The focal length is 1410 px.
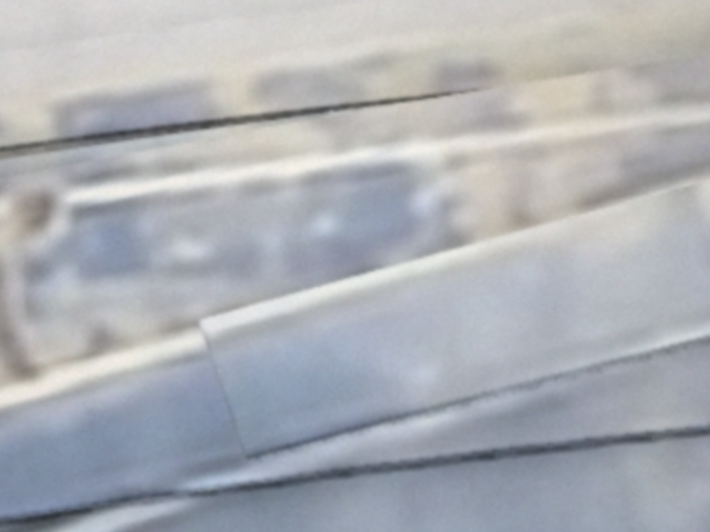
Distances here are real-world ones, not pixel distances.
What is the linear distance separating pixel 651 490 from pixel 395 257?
4.4 centimetres

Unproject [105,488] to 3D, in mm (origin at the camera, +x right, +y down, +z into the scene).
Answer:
(-33, 29, 186)

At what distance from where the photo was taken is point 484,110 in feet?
0.643

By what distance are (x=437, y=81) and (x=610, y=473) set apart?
0.199 ft

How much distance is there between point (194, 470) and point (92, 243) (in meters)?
0.036

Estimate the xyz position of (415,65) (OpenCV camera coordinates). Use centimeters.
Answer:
(0.9, -2.9, 20.5)

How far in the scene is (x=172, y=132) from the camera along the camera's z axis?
0.208 meters

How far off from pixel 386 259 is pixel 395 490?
31 mm

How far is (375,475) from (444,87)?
57 mm

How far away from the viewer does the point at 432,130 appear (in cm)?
19.6

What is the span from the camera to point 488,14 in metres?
0.207

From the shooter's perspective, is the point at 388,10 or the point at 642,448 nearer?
the point at 642,448

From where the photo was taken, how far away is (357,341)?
7.30 inches

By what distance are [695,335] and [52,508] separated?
3.39 inches

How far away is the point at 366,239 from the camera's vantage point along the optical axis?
0.631 ft

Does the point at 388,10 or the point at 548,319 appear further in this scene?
the point at 388,10

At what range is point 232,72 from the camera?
20.8 cm

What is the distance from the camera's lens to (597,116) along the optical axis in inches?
7.63

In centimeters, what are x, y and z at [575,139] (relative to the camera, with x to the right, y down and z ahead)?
(3.0, -1.7, 19.3)

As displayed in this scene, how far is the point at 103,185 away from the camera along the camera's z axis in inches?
7.86

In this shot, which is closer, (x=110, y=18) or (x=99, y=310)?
(x=99, y=310)
